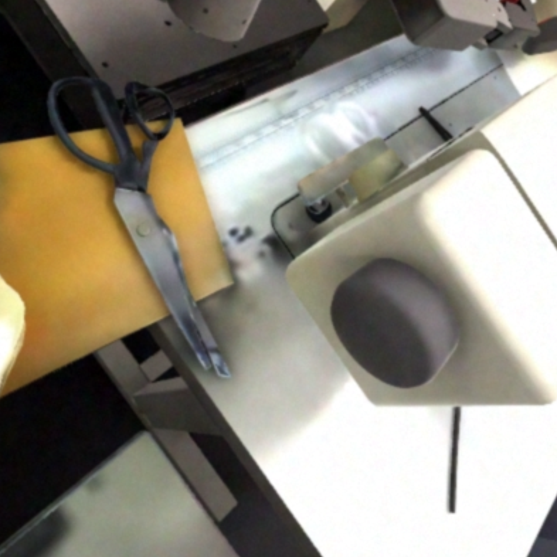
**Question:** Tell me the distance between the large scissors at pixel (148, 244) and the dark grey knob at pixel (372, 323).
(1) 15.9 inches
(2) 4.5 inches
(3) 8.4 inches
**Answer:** (3) 8.4 inches

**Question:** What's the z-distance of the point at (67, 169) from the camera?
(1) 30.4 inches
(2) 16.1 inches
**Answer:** (2) 16.1 inches

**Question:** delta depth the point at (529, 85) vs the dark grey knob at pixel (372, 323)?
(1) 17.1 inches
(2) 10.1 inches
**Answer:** (1) 17.1 inches

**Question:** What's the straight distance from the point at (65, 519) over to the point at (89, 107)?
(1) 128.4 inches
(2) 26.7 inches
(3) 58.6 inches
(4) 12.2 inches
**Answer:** (2) 26.7 inches

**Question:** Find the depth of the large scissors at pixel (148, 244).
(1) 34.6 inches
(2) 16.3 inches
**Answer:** (2) 16.3 inches

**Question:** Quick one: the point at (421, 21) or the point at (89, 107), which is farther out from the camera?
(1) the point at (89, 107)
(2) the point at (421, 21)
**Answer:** (1) the point at (89, 107)

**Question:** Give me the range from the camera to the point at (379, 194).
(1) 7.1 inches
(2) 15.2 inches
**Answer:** (2) 15.2 inches

